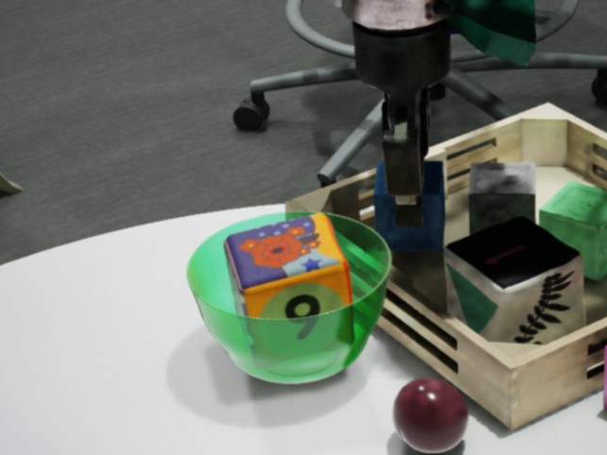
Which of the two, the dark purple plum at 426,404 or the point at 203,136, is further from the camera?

point at 203,136

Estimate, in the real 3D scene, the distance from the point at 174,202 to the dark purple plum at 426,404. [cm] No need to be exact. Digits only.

191

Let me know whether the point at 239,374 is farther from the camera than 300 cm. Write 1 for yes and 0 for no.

0

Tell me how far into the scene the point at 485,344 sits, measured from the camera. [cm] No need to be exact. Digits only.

114

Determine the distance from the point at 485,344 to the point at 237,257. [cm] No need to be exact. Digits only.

19

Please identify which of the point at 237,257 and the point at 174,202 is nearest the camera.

point at 237,257

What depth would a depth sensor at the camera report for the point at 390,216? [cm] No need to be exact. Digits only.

130

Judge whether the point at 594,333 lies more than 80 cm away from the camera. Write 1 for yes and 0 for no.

1

